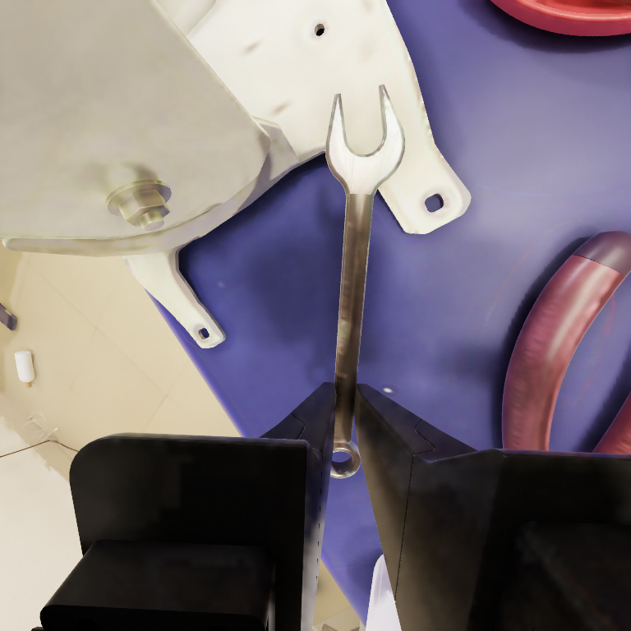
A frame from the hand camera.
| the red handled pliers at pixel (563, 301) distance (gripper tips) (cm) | 9.1 |
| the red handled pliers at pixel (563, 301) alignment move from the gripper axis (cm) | 8.4 to the right / 3.5 up |
